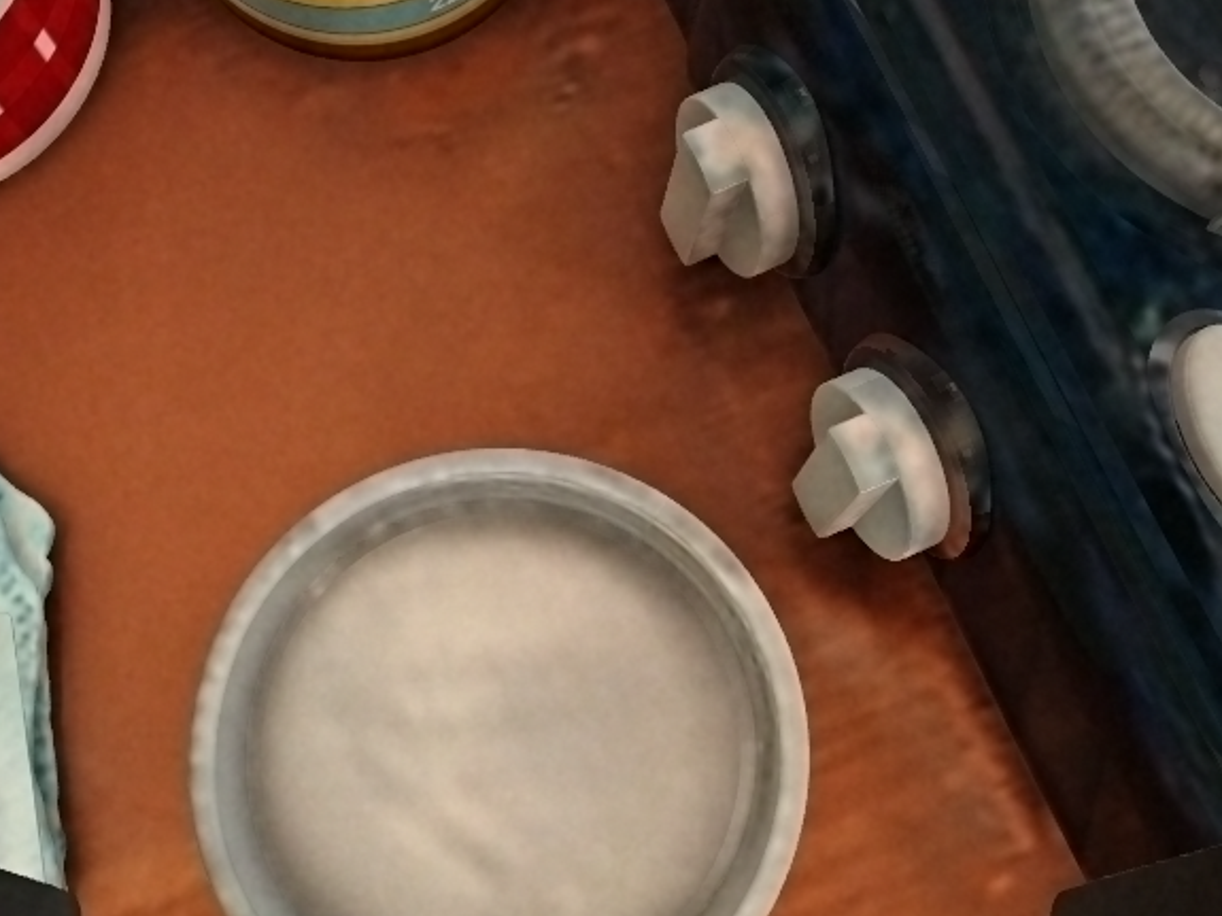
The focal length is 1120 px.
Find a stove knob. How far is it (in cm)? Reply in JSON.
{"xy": [747, 217], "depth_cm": 16.5}
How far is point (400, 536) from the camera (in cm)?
13.5
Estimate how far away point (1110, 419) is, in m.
0.140
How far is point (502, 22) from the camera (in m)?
0.195
